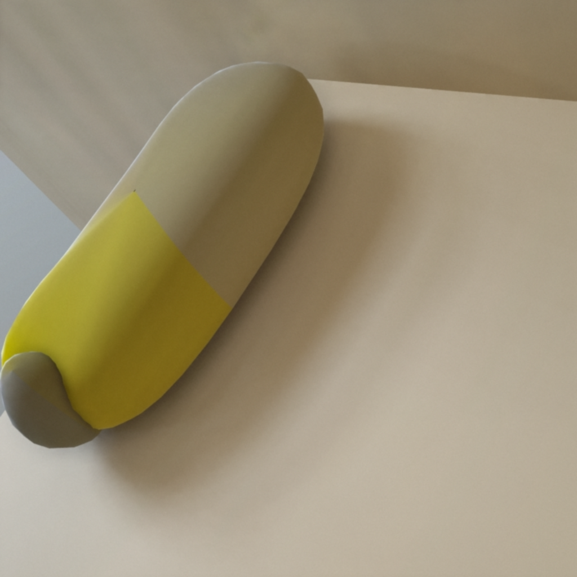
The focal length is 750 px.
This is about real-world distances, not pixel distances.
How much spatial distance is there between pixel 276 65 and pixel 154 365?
117 millimetres

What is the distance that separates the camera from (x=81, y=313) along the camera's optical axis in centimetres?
22.6

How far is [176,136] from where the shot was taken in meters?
0.25

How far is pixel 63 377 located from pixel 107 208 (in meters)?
0.06

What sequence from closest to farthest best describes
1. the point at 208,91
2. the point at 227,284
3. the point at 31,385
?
1. the point at 31,385
2. the point at 227,284
3. the point at 208,91

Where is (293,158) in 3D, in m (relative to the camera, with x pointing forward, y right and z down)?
(0.251, 0.002, -0.043)

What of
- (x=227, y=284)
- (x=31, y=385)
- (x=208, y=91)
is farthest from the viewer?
(x=208, y=91)

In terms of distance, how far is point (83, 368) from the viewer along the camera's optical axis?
8.67 inches

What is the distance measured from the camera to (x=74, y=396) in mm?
222

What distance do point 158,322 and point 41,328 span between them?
3.8 cm

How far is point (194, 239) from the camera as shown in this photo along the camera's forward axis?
0.754 ft

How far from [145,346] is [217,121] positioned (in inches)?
3.12

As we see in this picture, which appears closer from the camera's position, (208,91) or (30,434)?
(30,434)

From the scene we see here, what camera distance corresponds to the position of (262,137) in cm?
24.4

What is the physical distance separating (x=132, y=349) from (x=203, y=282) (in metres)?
0.03

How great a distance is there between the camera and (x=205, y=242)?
0.757ft

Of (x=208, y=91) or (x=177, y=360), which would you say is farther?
(x=208, y=91)

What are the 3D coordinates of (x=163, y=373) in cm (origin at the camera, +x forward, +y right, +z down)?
(23.0, -3.8, 2.6)

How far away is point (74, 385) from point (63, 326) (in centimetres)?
1.9

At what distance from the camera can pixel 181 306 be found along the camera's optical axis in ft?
0.75

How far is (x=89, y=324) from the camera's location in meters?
0.22

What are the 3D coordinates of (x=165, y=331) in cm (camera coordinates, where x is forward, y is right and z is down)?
(22.6, -3.7, 1.3)
